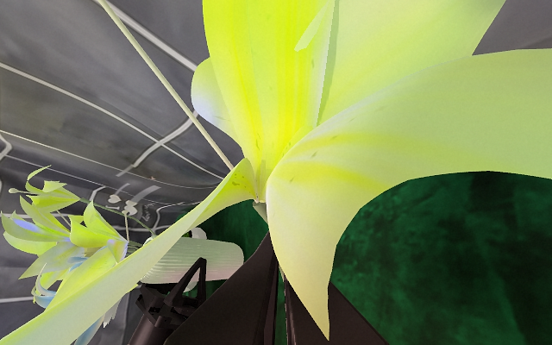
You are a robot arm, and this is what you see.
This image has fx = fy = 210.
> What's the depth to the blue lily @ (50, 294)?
Its depth is about 0.248 m.
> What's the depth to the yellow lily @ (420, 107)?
Its depth is about 0.020 m.
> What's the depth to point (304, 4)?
Its depth is about 0.046 m.
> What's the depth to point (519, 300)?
Its depth is about 0.196 m.
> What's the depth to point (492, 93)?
Its depth is about 0.017 m.
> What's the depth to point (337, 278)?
Its depth is about 0.309 m.
